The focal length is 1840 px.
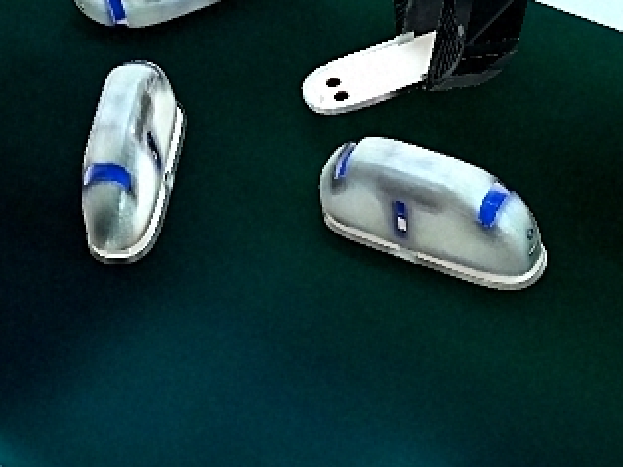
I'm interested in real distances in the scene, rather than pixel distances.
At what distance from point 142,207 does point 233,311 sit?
0.201ft

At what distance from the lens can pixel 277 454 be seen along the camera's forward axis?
2.280ft

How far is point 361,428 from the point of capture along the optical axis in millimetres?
698

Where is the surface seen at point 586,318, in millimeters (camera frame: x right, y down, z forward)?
(107, 33, 719)

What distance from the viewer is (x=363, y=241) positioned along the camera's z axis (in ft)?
2.484

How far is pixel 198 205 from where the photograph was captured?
0.790 m

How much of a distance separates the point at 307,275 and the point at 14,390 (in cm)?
12.7

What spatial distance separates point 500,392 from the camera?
70.0cm

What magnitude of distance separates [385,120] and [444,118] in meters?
0.026

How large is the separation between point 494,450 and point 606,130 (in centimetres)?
17.2

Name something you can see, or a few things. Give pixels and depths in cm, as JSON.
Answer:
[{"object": "white cover", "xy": [405, 60], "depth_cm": 80.5}]

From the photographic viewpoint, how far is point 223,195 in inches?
31.16

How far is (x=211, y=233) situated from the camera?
0.777 meters

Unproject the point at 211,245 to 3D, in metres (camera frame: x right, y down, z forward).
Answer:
(-0.042, 0.005, 0.773)

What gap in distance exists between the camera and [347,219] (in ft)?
2.480
